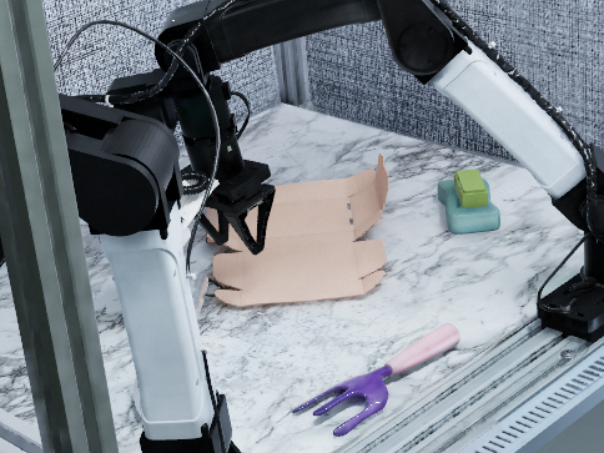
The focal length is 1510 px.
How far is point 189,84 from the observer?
1605mm

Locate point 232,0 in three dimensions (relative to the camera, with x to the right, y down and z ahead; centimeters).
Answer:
(-7.3, -23.6, 159.1)

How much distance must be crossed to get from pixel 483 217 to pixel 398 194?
16.7cm

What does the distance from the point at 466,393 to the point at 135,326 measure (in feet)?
1.592

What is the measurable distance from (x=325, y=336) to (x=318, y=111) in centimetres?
77.1

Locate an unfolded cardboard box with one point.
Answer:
[320,253]

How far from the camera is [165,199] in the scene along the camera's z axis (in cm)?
115.7

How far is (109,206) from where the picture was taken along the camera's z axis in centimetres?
114.1

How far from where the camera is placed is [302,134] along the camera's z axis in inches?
88.21

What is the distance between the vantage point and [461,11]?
2136 mm

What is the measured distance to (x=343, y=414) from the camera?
156.3 centimetres

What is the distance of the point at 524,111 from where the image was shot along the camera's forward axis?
5.291ft

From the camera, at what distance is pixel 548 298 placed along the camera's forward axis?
1684mm

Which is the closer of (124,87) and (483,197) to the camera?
(124,87)

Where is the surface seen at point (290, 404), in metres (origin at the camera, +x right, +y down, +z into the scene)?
(-0.012, 0.187, 1.588)

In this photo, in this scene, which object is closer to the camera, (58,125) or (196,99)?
(58,125)

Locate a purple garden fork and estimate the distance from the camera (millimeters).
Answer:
[368,381], 1581 millimeters

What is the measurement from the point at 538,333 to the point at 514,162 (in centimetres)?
49.1

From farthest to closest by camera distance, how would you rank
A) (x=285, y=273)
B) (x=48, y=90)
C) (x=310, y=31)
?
(x=285, y=273) → (x=310, y=31) → (x=48, y=90)
